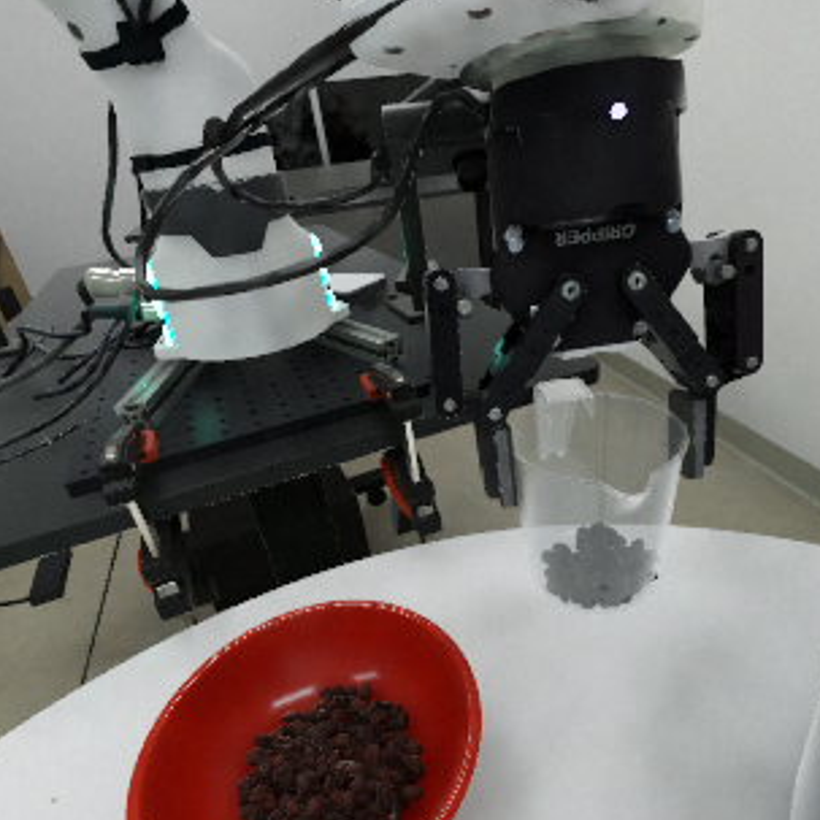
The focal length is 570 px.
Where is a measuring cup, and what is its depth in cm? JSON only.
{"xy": [583, 550], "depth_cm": 25.2}
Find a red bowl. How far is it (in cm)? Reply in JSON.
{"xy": [169, 815], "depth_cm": 26.1}
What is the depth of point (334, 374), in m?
0.543
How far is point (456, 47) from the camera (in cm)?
17.3
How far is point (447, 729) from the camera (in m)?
0.295
